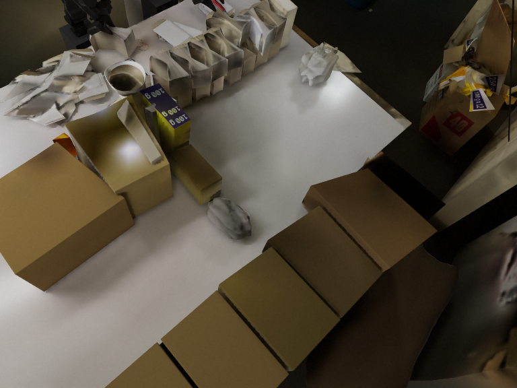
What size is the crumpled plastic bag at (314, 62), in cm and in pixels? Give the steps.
Real size ~ 16.0 cm
Edge pixels: (302, 56), (331, 70)
Size in the image = sqrt((331 - 302)**2 + (70 - 56)**2) = 32 px
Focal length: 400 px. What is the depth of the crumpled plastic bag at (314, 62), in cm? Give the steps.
Distance from the camera = focal length * real size / size in the image = 400 * 16.0 / 32 = 200.0 cm
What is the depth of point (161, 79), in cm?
172.6
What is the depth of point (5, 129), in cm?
161.6
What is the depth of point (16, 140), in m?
1.603
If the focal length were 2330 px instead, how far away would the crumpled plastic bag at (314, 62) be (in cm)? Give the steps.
Distance from the camera = focal length * real size / size in the image = 2330 * 16.0 / 32 = 1165.0 cm
